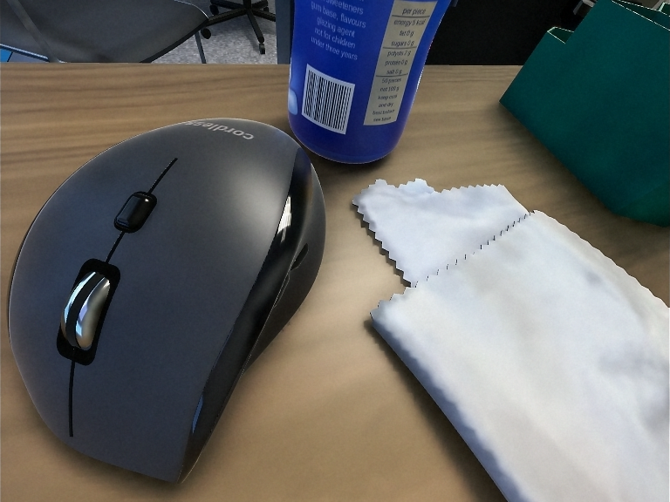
1. Estimate depth: point (364, 23). Reply in plain English.
The distance from the camera to point (364, 23) is 3.1 inches.
2. Between point (232, 126) and the black mouse at (125, 253), which is at greater depth? Reply in plain English.
Of the two, point (232, 126) and the black mouse at (125, 253), the farther is point (232, 126).
3. Is point (652, 146) in front of point (516, 66), as seen from the camera?
yep
4. Which one is closer to the lens, point (555, 295) or point (331, 176), in this image? Reply in plain English.
Of point (555, 295) and point (331, 176), the shallower in depth is point (555, 295).
5. distance from camera to point (3, 438)? Reply in plain English.
From the viewpoint of this photo, point (3, 438) is 2.4 inches away.
